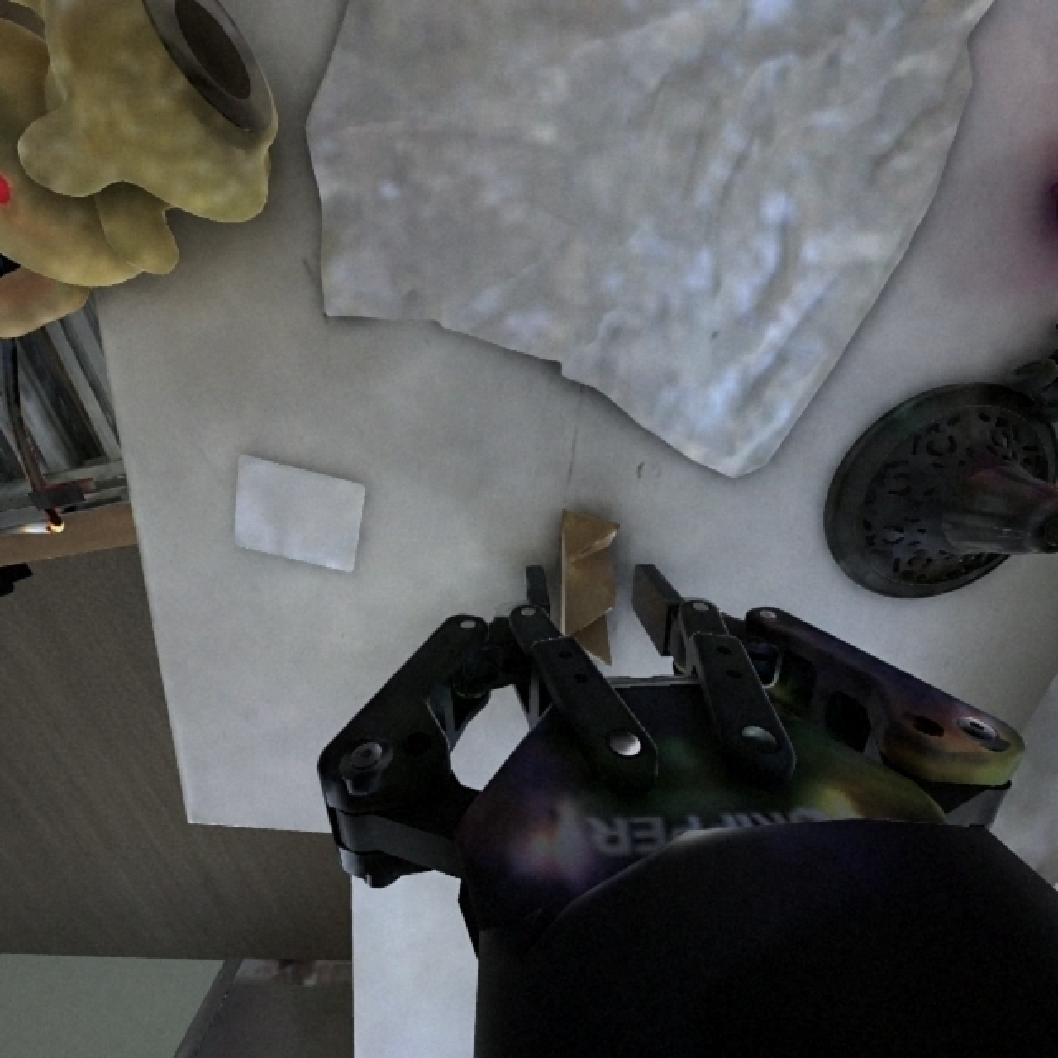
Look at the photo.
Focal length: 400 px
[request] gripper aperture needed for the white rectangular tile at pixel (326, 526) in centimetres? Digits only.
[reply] 5.1
